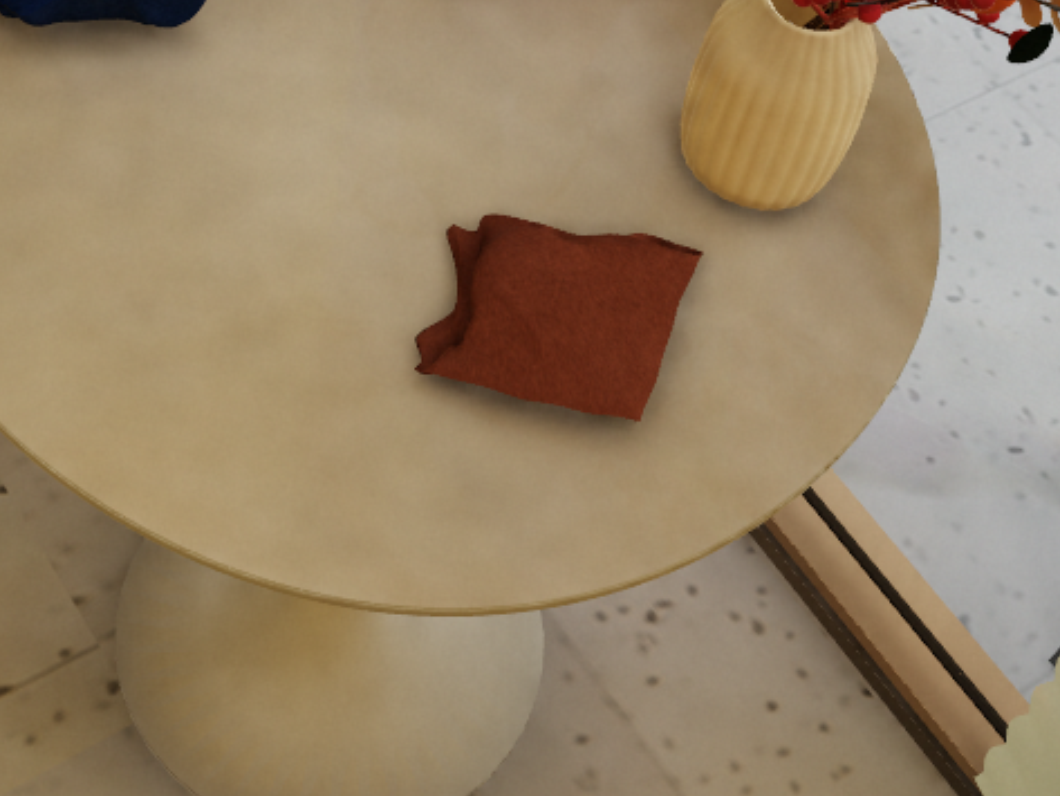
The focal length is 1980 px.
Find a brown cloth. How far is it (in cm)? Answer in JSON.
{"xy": [619, 303], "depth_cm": 118.4}
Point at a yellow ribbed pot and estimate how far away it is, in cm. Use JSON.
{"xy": [767, 124], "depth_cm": 121.9}
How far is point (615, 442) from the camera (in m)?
1.159
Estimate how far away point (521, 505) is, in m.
1.123
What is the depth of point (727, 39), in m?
1.220
